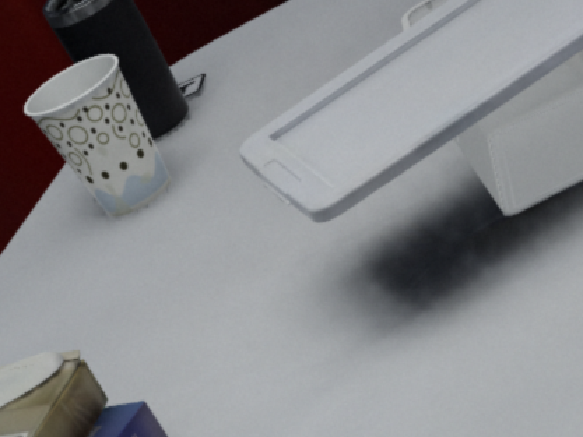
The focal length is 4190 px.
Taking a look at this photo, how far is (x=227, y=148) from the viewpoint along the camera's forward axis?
3.482 m

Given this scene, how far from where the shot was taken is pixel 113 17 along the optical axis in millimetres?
3538

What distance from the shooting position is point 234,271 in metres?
3.241

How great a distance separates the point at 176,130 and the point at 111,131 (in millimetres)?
161

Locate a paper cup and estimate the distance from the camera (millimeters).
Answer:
(127, 155), 3441 millimeters

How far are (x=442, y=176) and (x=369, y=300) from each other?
17.3cm

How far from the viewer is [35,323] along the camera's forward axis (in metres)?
3.360

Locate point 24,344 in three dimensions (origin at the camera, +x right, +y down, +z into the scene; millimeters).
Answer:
(-212, 100, 3333)

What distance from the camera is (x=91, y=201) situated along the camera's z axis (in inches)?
139.28

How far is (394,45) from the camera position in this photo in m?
3.099

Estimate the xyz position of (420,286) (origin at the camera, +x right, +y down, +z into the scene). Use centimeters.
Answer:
(9.3, 5.0, 303.4)

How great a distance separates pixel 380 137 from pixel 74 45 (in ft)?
2.045

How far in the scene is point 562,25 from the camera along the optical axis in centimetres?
298.2

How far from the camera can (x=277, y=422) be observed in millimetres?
2956

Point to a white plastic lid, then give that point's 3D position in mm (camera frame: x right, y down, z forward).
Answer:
(414, 91), at (89, -92, 3021)
